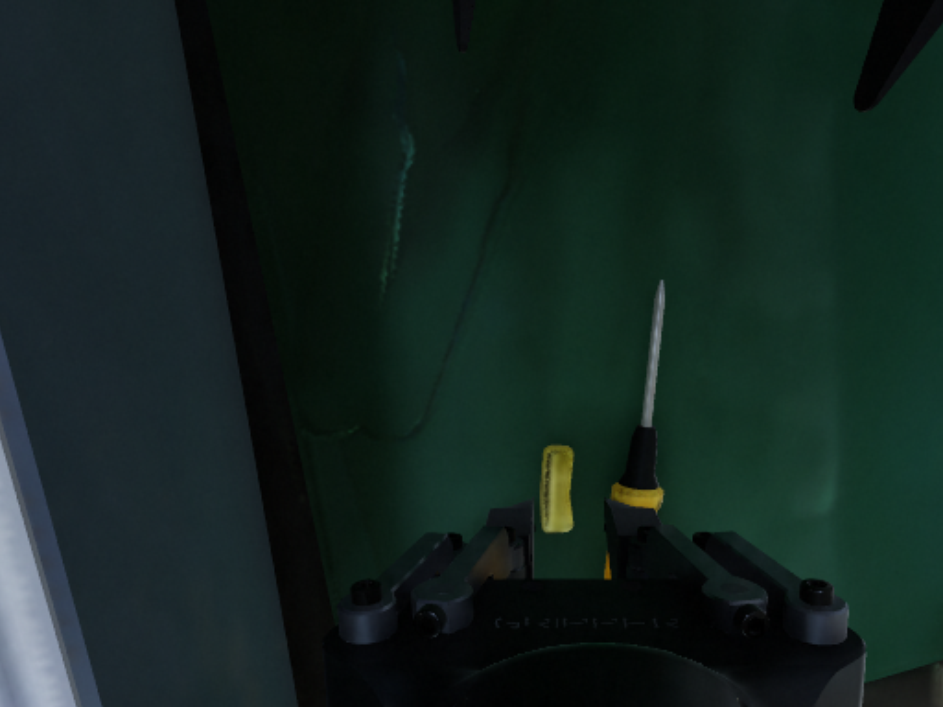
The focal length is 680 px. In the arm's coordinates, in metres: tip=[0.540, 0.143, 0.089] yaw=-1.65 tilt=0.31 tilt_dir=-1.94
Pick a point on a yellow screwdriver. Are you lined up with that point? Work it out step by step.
Yellow screwdriver: pixel (632, 481)
Going straight down, the gripper lands at: (544, 479)
Offset right in the image ≈ 0.032 m
Offset up in the image ≈ -0.002 m
Image right, in the arm's axes = (cos(yaw), sin(yaw)) = (cos(-1.65), sin(-1.65)) = (-0.079, -0.997)
Image up, in the arm's axes = (-sin(yaw), cos(yaw)) = (0.997, -0.079)
Move = offset right × image right + offset up × image up = 0.032 × (-0.079, -0.997) + (-0.002) × (0.997, -0.079) = (-0.005, -0.032) m
New position = tip + move = (0.540, 0.143) + (-0.005, -0.032) = (0.535, 0.111) m
Length of the move = √((-0.005)² + (-0.032)²) = 0.032 m
Lined up (within 0.02 m)? 0.032 ≥ 0.02, so no
